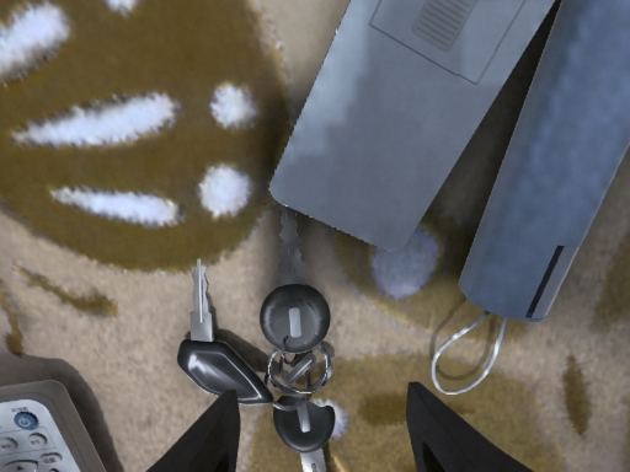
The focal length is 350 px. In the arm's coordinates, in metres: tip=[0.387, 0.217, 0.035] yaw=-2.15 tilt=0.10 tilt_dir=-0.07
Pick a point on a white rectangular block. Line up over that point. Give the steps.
White rectangular block: at (345, 157)
Going straight down, the gripper lands at: (323, 325)
Offset right in the picture ≈ 0.008 m
Offset up in the picture ≈ 0.068 m
Picture right, in the arm's axes = (cos(yaw), sin(yaw)) = (cos(-2.15), sin(-2.15)) = (-0.547, -0.837)
Picture up, in the arm's axes = (-sin(yaw), cos(yaw)) = (0.837, -0.547)
Move = offset right · picture right + offset up · picture up = 0.008 · (-0.547, -0.837) + 0.068 · (0.837, -0.547) = (0.053, -0.044) m
Goal = tip + move = (0.387, 0.217) + (0.053, -0.044) = (0.440, 0.173) m
Length of the move = √(0.053² + (-0.044)²) = 0.069 m
Already lined up (within 0.02 m)? 0.069 ≥ 0.02, so no
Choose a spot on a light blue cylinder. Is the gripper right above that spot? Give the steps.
Light blue cylinder: at (534, 256)
Going straight down, the gripper lands at: (323, 325)
Offset right in the picture ≈ 0.067 m
Offset up in the picture ≈ 0.036 m
Picture right, in the arm's axes = (cos(yaw), sin(yaw)) = (cos(-2.15), sin(-2.15)) = (-0.547, -0.837)
Picture up, in the arm's axes = (-sin(yaw), cos(yaw)) = (0.837, -0.547)
Move = offset right · picture right + offset up · picture up = 0.067 · (-0.547, -0.837) + 0.036 · (0.837, -0.547) = (-0.007, -0.076) m
Goal = tip + move = (0.387, 0.217) + (-0.007, -0.076) = (0.380, 0.141) m
Length of the move = √((-0.007)² + (-0.076)²) = 0.076 m
Lined up (within 0.02 m)? 0.076 ≥ 0.02, so no
